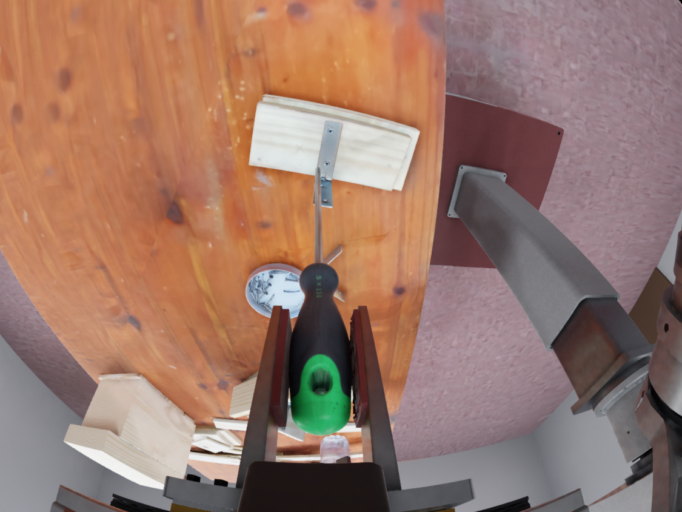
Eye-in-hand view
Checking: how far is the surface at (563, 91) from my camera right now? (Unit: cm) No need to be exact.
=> I'd estimate 97 centimetres.
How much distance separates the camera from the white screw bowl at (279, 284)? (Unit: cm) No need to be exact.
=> The white screw bowl at (279, 284) sits about 43 centimetres away.
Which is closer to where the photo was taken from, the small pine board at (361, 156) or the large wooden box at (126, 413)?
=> The small pine board, I think.
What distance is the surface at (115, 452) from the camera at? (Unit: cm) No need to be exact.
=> The surface at (115, 452) sits about 40 centimetres away.
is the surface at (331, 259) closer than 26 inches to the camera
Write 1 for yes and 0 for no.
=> 1
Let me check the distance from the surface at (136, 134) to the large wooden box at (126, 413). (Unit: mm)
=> About 561 millimetres apart.
